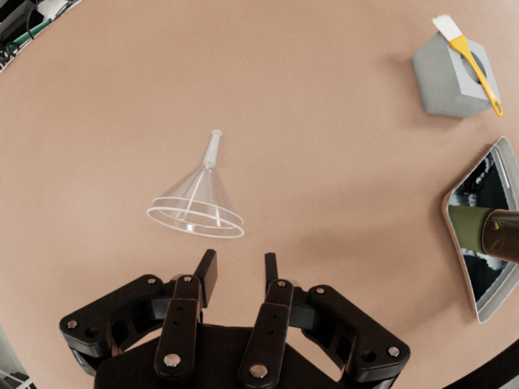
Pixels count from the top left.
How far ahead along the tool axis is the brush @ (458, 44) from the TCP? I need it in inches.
Along the tool axis, the brush @ (458, 44) sits beyond the tool tip by 2.5 in.
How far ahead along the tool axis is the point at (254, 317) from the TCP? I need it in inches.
Along the tool axis, the point at (254, 317) sits beyond the tool tip by 3.7 in.
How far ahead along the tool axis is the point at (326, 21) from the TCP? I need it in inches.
Along the tool axis, the point at (326, 21) sits beyond the tool tip by 6.5 in.
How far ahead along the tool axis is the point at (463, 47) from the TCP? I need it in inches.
Along the tool axis, the point at (463, 47) sits beyond the tool tip by 2.5 in.
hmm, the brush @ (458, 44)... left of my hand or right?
Horizontally, the brush @ (458, 44) is offset from the gripper to the right.
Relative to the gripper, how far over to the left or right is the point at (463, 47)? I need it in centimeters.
I need to move sideways to line up with the point at (463, 47), and the move is 26.1 cm right.
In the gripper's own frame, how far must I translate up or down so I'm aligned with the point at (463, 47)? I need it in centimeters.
The up/down offset of the point at (463, 47) from the tool axis, in gripper coordinates, is 22.0 cm up.
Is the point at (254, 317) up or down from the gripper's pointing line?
In the gripper's frame, the vertical direction toward the point at (254, 317) is down.
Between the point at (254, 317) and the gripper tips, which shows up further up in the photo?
The gripper tips are further up in the photo.
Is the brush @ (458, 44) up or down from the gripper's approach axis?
To aim directly at the brush @ (458, 44), the end effector must shift, in its own frame, up.
